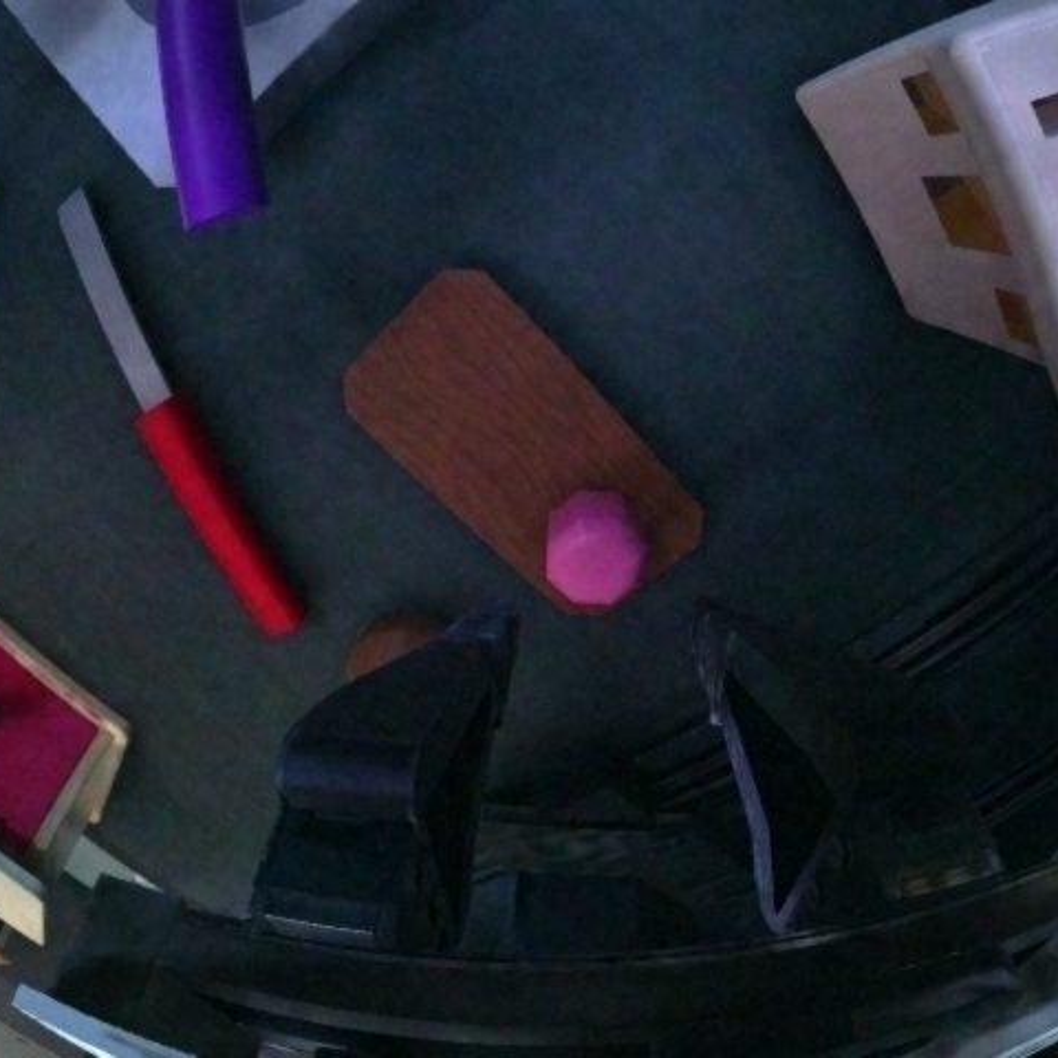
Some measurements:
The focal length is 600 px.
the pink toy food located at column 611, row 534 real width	2.7 cm.
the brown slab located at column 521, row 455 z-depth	16.8 cm.
